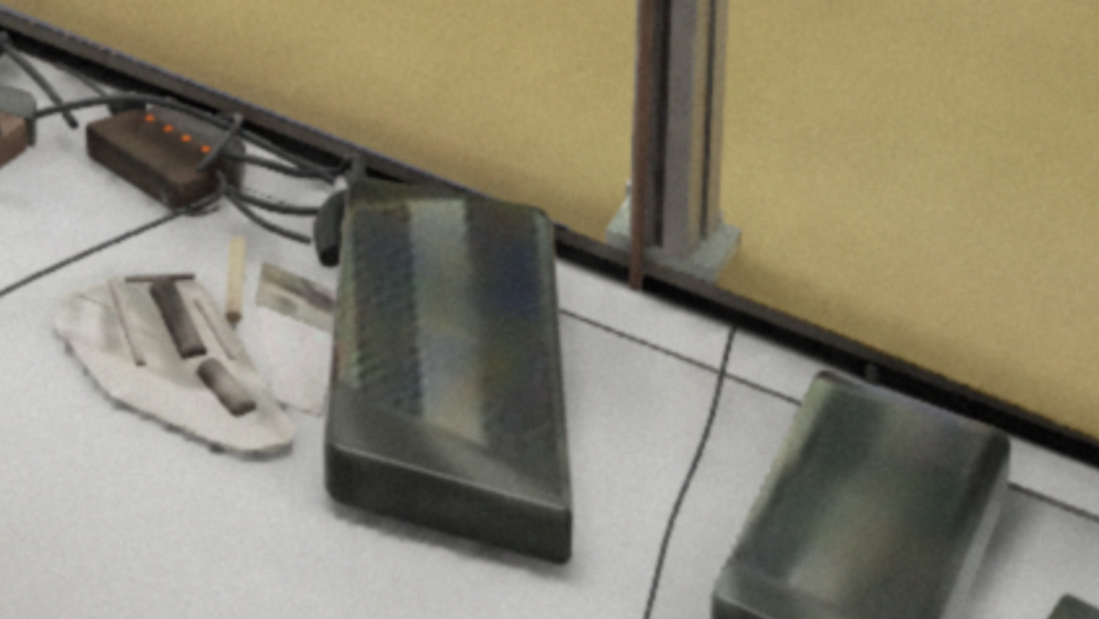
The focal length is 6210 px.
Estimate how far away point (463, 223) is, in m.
3.577
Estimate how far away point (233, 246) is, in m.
3.618
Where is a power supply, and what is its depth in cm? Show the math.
Position in the image: (452, 382)
Endpoints: (331, 358), (563, 380)
Size in pixels = √((563 − 331)² + (380 − 358)²) = 233 px
Physical size ≈ 13.1 cm
Distance from the camera = focal length × physical size ÷ size in pixels = 6210 × 13.1 ÷ 233 = 349.1 cm
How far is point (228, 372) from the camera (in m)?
3.521
